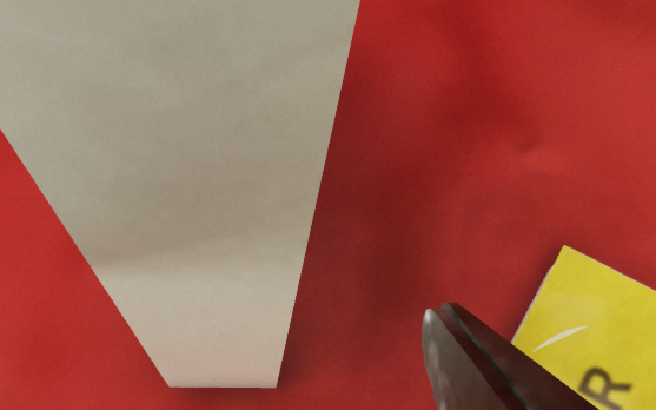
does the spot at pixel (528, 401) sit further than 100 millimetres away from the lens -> nope
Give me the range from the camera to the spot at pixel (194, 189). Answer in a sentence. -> From the lens, the spot at pixel (194, 189) is about 66 millimetres away.
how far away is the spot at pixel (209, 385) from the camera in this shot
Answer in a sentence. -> The camera's distance to the spot at pixel (209, 385) comes out to 168 millimetres.
